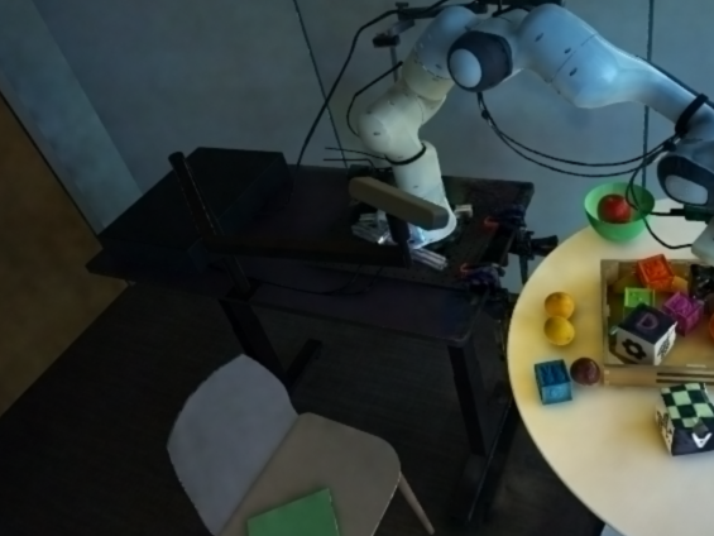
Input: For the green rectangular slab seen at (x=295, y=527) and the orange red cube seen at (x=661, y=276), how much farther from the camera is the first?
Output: Approximately 0.60 m.
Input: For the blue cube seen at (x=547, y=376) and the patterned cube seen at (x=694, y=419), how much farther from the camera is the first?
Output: Approximately 0.16 m.
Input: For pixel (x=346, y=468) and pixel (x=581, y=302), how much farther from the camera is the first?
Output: Approximately 0.60 m.
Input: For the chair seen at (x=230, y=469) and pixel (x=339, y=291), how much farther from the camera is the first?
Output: Approximately 0.30 m.
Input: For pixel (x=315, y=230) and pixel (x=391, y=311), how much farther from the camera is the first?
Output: Approximately 0.32 m.
